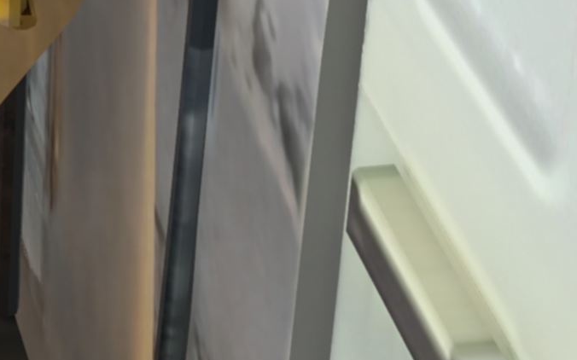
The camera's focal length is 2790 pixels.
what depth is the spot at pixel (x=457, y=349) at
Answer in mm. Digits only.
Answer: 922
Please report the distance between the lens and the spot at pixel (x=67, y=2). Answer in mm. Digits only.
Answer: 1355
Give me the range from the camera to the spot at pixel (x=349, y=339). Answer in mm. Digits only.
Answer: 1093
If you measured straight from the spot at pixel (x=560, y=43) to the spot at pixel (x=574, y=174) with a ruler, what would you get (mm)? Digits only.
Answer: 40
